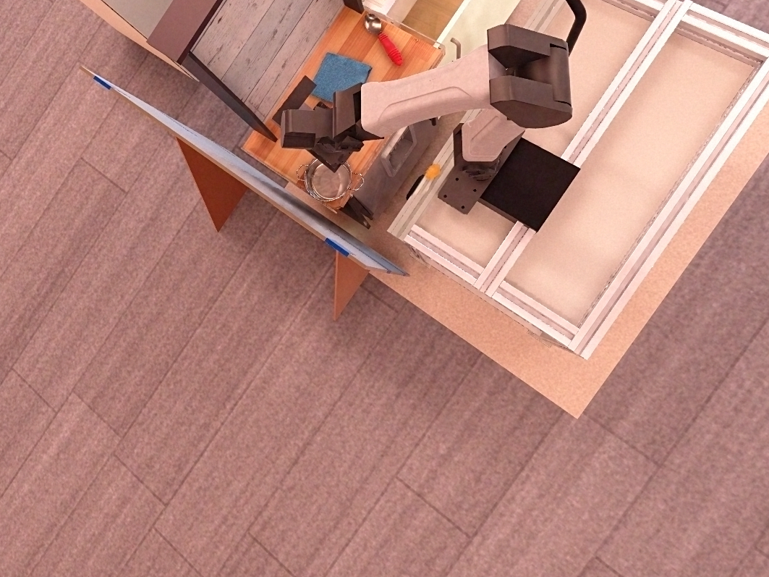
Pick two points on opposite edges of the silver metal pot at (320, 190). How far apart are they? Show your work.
Actual size ≈ 9.9 cm
Edges: (306, 188), (350, 167)
Size in pixels = √((350 - 306)² + (188 - 167)²) = 49 px
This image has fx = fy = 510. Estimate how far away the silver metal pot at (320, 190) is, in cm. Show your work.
Depth = focal length · actual size / size in pixels = 510 · 9.9 / 49 = 103.0 cm
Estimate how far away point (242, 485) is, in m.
1.551
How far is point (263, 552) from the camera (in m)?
1.510
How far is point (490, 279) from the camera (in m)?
0.980
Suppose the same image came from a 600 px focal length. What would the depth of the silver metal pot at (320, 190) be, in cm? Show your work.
Depth = focal length · actual size / size in pixels = 600 · 9.9 / 49 = 121.2 cm
